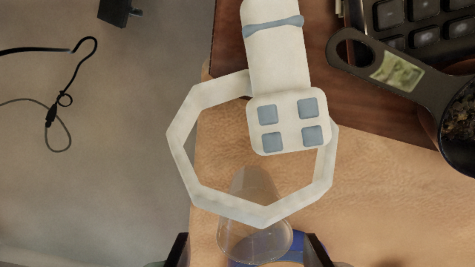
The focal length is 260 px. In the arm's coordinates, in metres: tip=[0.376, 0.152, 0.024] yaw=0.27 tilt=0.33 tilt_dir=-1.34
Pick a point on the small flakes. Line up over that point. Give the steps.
Small flakes: pixel (465, 104)
Going straight down, the gripper lands at: (245, 186)
Offset right in the image ≈ 0.154 m
Offset up in the image ≈ 0.076 m
Image right, in the arm's axes = (cos(yaw), sin(yaw)) = (cos(0.27), sin(0.27)) = (0.964, 0.267)
Image up, in the arm's axes = (-sin(yaw), cos(yaw)) = (-0.267, 0.964)
Move = offset right × image right + offset up × image up = 0.154 × (0.964, 0.267) + 0.076 × (-0.267, 0.964) = (0.128, 0.114) m
Target = tip + move = (0.376, 0.152) + (0.128, 0.114) = (0.504, 0.266) m
Distance to move = √(0.128² + 0.114²) = 0.171 m
Lined up already (within 0.02 m)? 0.171 ≥ 0.02, so no
